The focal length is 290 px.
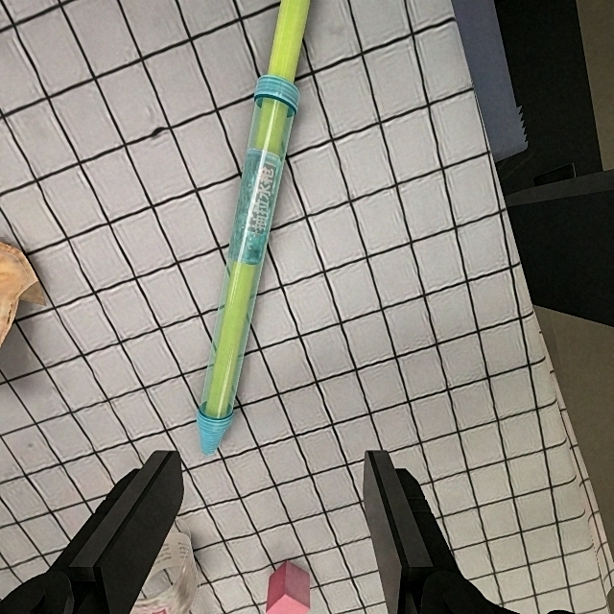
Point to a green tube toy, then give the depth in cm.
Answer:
(239, 295), 22.2 cm

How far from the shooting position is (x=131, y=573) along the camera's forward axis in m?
0.071

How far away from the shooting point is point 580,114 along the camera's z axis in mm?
724

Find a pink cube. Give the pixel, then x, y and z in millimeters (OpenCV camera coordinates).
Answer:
(281, 594), at (-25, 285, 290)

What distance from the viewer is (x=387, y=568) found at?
0.071m

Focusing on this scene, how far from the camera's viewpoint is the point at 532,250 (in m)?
0.376

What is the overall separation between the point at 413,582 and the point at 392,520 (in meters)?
0.011

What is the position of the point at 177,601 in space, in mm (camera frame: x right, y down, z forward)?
(-118, 266, 264)

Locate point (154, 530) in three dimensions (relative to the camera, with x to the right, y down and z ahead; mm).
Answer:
(-43, 63, 82)

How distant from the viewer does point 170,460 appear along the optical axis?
91 mm

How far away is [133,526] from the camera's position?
2.84 inches

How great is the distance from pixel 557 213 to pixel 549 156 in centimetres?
61.2

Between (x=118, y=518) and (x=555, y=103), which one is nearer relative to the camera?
(x=118, y=518)

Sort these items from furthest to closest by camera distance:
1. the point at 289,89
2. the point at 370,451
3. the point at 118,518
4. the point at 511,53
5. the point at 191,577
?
the point at 511,53 > the point at 191,577 > the point at 289,89 > the point at 370,451 > the point at 118,518

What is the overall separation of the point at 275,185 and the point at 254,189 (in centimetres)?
1.6

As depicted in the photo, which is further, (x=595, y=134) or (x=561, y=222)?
(x=595, y=134)

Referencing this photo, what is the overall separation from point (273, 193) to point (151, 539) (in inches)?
7.81

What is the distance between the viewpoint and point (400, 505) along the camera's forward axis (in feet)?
0.245

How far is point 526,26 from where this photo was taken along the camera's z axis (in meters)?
0.681
